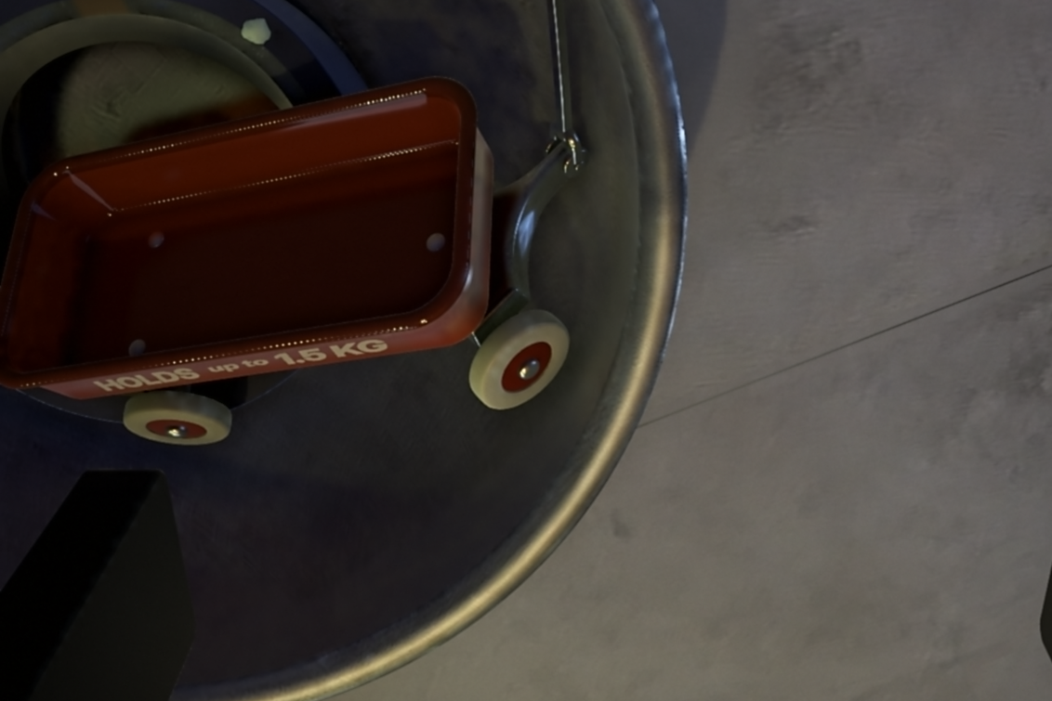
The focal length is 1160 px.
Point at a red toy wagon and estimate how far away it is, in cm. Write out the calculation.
Pixel: (291, 217)
Endpoints: (18, 209), (580, 144)
Apparent size = √((580 - 18)² + (209 - 144)²) = 566 px
Actual size ≈ 11.4 cm
Distance = focal length · actual size / apparent size = 1160 · 11.4 / 566 = 23.4 cm
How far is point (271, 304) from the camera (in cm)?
22.3
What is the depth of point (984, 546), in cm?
30.8
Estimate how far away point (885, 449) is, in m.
0.30
